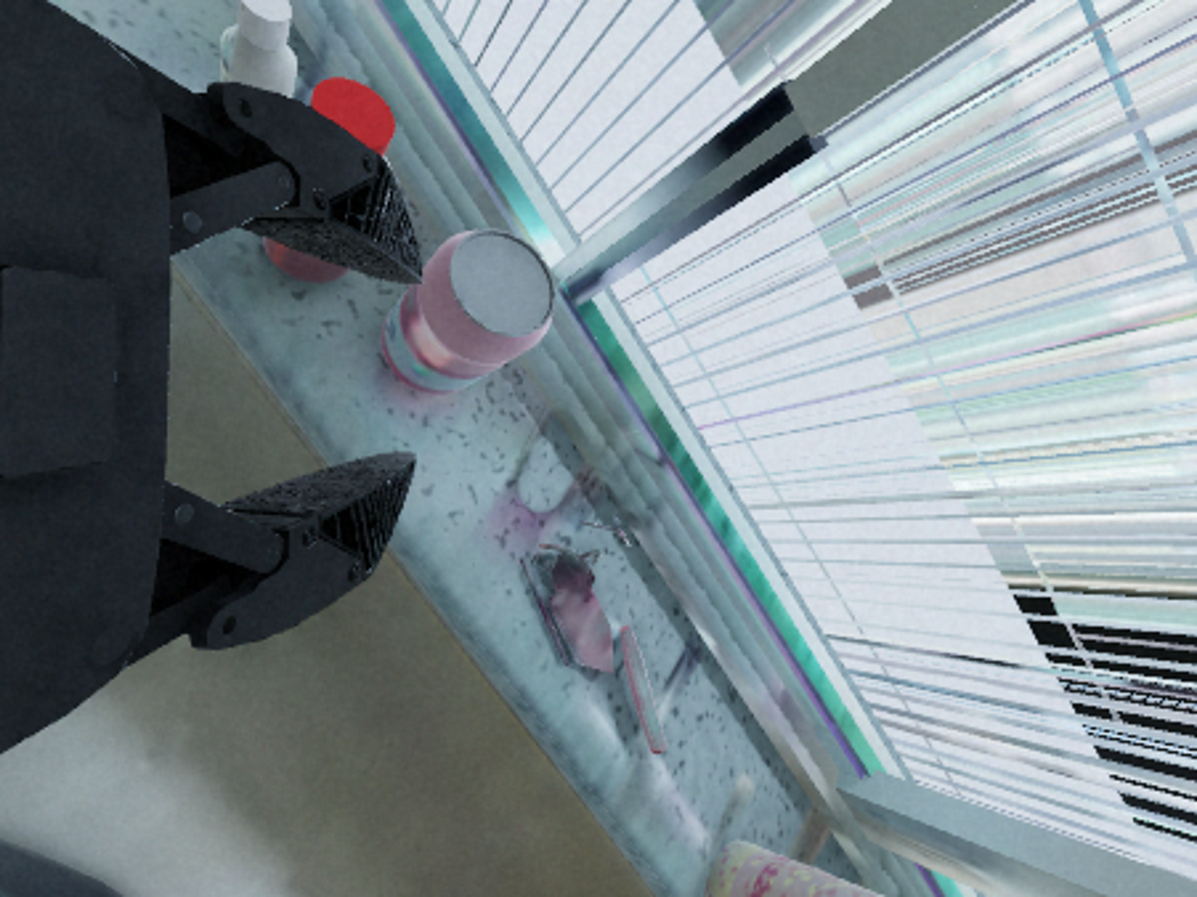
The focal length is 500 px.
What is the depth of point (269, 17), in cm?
22.3
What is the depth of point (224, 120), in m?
0.09
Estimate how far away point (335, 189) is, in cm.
12.2
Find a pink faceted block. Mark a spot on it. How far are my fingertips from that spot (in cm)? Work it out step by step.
Where the fingertips would meet: pixel (410, 367), depth ≈ 19.6 cm
Pink faceted block: pixel (595, 635), depth ≈ 33.3 cm
Ahead = object depth - fingertip depth = 33.3 - 19.6 = 13.7 cm
Right of the fingertips ≈ 6.7 cm
Down from the fingertips ≈ 17.5 cm
Straight-line distance = √(ahead² + right² + down²) = √(13.7² + 6.7² + 17.5²) = 23.2 cm
